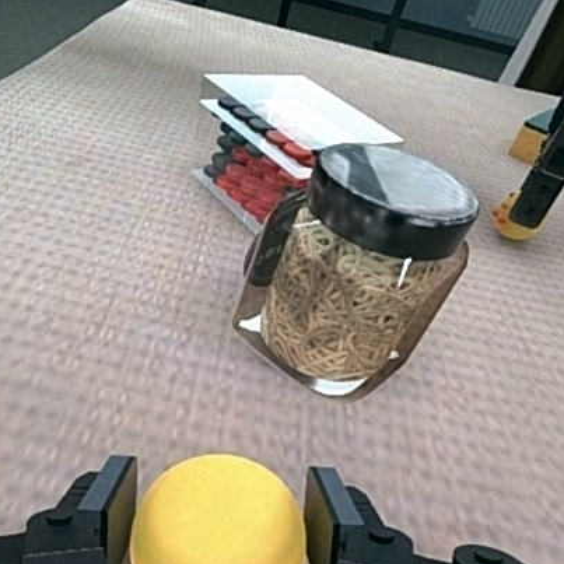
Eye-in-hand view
direct distance the yellow dome seen at [226, 563]–the small yellow toy bird seen at [505, 226] - 14.7 inches
direct distance the clear box seen at [252, 188]–the glass jar seen at [304, 325] - 5.5 inches
direct distance pixel [51, 526]–pixel [382, 217] - 6.0 inches
direct distance pixel [230, 497]–pixel [270, 524] - 0.5 inches
direct distance pixel [112, 515]–pixel [360, 504] - 2.3 inches
distance camera to the glass jar seen at [304, 325] - 9.3 inches
more remote of pixel [371, 164] and the small yellow toy bird seen at [505, 226] - the small yellow toy bird seen at [505, 226]
foreground pick, the clear box seen at [252, 188] vs the yellow dome seen at [226, 563] - the yellow dome
